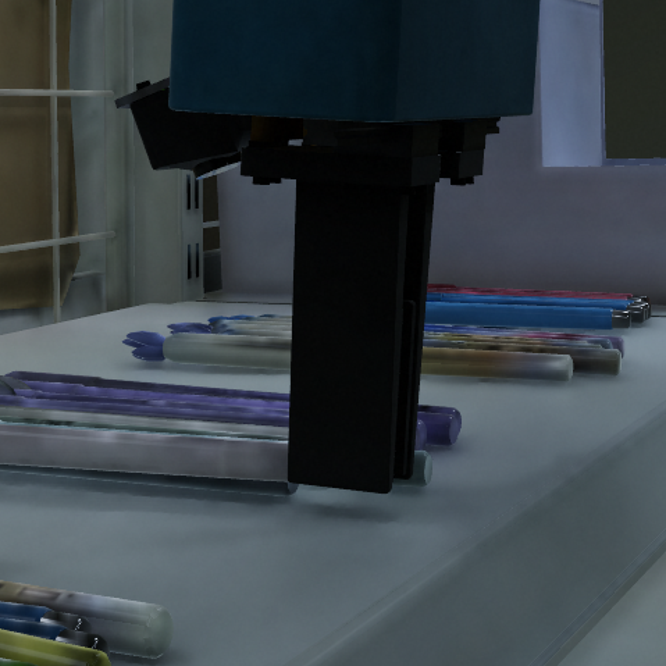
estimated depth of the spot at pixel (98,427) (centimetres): 54.6
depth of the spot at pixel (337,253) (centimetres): 46.2
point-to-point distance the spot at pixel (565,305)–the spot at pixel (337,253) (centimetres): 44.4
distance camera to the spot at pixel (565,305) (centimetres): 89.5
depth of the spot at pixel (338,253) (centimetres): 46.2
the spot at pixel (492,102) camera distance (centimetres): 48.2
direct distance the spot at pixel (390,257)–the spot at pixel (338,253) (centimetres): 1.2
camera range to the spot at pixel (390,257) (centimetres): 45.9
